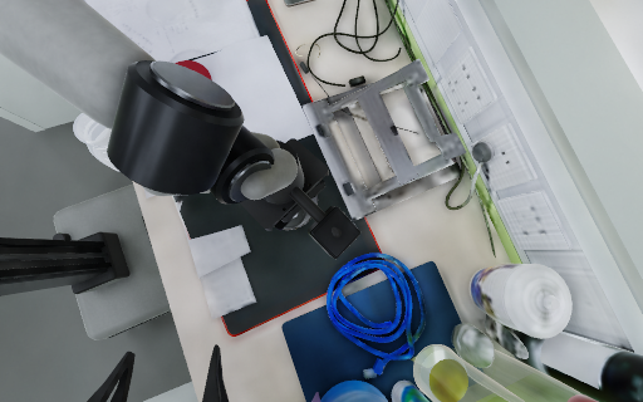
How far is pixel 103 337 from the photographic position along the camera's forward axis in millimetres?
926

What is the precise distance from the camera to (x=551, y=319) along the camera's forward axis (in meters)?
0.381

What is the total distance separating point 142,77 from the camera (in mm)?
139

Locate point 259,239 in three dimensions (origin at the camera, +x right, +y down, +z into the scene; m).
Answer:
(-0.105, 0.065, 0.477)

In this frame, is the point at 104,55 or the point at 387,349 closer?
the point at 104,55

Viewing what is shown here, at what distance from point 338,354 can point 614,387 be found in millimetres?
339

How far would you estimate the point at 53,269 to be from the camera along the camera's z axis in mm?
661

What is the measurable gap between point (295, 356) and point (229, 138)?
404 mm

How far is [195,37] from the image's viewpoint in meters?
0.528

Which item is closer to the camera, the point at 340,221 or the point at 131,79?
the point at 131,79

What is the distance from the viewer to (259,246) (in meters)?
0.475

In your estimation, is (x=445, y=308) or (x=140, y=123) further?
(x=445, y=308)

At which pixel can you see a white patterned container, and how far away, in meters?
(489, 302), 0.425 meters

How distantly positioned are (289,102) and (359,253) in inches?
11.94

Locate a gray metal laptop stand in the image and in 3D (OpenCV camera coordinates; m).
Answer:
(401,181), at (0.137, -0.033, 0.484)

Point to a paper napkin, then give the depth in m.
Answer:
[230, 292], 0.457 m

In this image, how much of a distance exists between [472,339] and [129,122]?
473mm

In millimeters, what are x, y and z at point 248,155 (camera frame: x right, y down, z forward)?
(-53, -33, 205)

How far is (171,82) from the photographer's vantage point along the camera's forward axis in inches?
5.63

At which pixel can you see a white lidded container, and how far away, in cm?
(529,303), 38.2 cm

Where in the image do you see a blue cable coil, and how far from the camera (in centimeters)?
(339,327), 45.4 centimeters

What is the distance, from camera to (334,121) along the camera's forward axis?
0.523 metres
